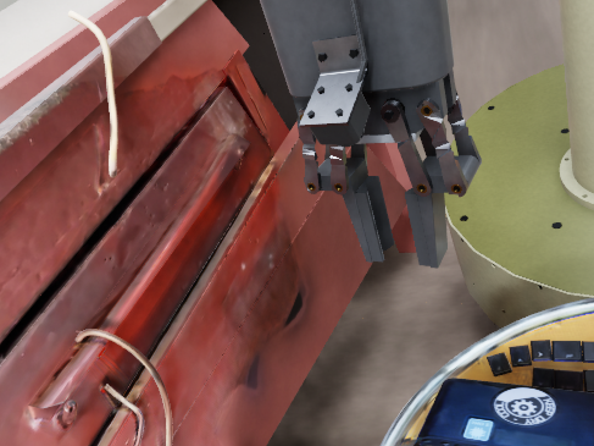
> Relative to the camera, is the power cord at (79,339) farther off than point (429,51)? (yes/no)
yes
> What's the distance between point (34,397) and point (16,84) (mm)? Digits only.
240
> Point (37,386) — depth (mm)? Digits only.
424
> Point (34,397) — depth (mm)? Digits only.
421
